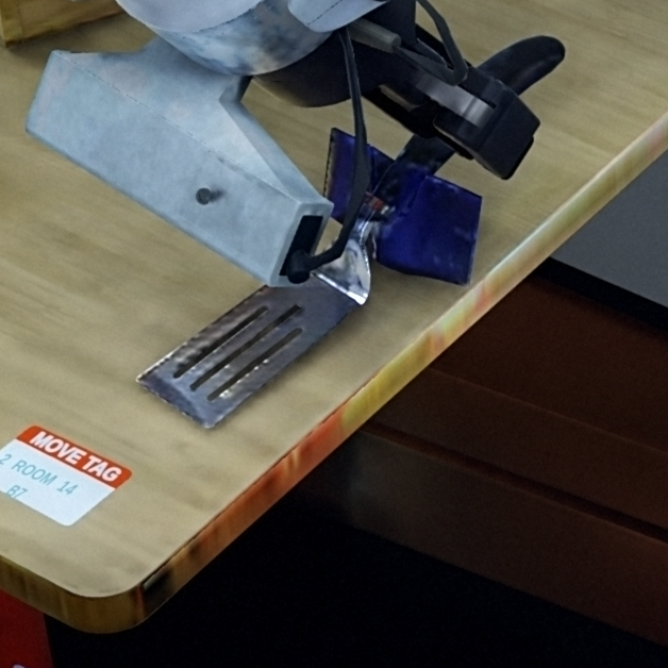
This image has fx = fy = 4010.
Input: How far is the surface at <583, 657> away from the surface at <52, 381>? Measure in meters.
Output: 1.24
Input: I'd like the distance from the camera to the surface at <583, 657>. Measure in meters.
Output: 2.80
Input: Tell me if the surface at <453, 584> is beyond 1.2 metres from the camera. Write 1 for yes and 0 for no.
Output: 1
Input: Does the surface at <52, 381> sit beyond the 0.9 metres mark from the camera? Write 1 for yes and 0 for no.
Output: 1
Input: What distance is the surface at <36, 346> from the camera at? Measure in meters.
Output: 1.62
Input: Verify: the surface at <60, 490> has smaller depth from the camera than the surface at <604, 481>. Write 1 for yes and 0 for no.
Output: 1
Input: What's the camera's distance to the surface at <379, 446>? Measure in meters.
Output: 2.84
